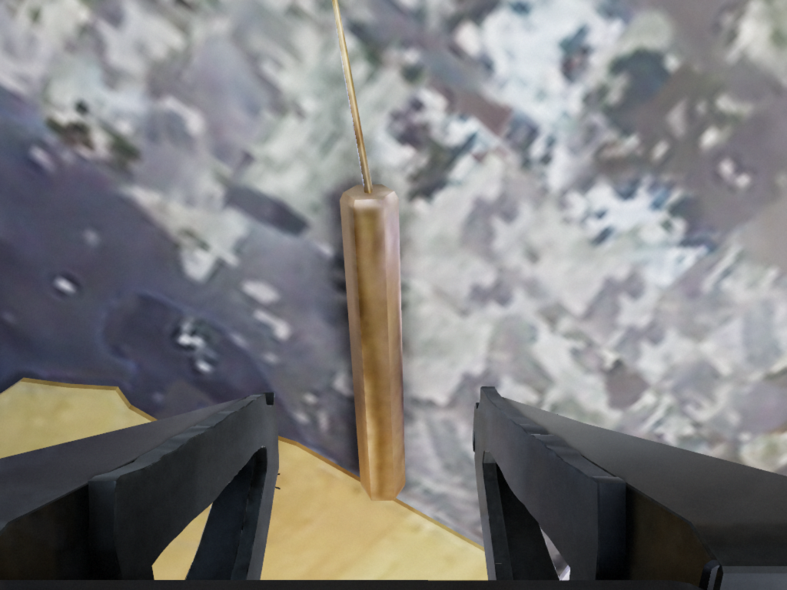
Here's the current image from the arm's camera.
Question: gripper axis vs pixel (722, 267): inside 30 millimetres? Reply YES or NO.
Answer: NO.

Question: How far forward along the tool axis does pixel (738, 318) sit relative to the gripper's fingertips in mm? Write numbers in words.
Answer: Twenty-two millimetres.

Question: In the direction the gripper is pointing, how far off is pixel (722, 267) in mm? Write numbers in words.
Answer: Twenty millimetres.

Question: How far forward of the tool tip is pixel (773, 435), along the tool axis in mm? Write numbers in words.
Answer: Twenty-seven millimetres.

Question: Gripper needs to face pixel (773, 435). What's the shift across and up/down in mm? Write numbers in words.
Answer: Right: ninety-eight millimetres / down: twenty-one millimetres.

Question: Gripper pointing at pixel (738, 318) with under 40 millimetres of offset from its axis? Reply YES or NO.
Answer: NO.

